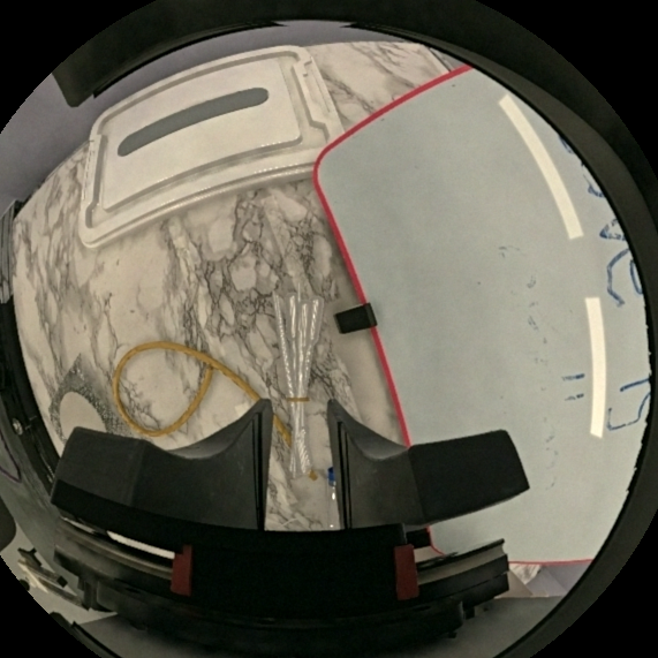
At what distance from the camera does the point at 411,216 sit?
0.489 ft

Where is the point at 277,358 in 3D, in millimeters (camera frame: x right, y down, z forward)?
(-43, 25, 212)

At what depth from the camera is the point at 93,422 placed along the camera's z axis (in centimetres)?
18.6

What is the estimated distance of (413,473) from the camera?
1.30 inches

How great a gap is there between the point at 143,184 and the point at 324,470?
32.4 centimetres

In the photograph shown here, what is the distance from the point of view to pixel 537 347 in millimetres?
121

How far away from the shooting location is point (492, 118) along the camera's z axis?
0.096 m

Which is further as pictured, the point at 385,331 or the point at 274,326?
the point at 274,326

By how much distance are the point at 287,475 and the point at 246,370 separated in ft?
0.354

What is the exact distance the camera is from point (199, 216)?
0.661 feet

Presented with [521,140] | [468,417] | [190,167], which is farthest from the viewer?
[190,167]

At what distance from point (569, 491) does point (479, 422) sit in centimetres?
10.6

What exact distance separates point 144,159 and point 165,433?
272mm

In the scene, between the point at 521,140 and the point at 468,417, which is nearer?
the point at 521,140

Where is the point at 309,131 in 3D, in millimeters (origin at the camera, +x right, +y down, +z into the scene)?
(-16, -185, 197)

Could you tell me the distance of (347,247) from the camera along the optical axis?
0.605 feet

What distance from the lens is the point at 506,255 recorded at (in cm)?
12.1

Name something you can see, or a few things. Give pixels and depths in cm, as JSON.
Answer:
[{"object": "grey wire gauze", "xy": [70, 415], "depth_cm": 17.9}, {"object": "yellow rubber tube", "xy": [184, 349], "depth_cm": 19.8}, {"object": "white plastic bin lid", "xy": [186, 158], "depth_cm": 18.0}]
